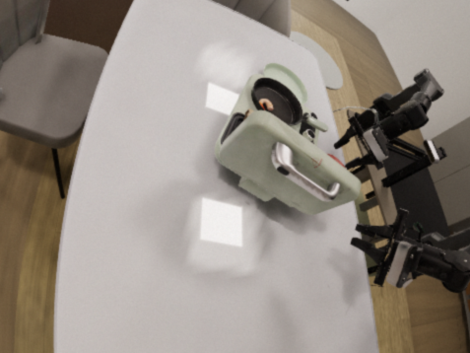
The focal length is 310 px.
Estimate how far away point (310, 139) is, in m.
0.808
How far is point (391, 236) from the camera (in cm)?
56.9
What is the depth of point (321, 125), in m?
0.823
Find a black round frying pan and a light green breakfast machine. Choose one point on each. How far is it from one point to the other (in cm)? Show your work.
Black round frying pan: at (272, 87), depth ≈ 83.0 cm
Light green breakfast machine: at (269, 175), depth ≈ 57.8 cm
Offset in the image plane ≈ 29.1 cm
Depth offset = 83.0 - 57.8 = 25.2 cm
Straight-line distance = √(offset in the image plane² + depth offset²) = √(29.1² + 25.2²) = 38.5 cm
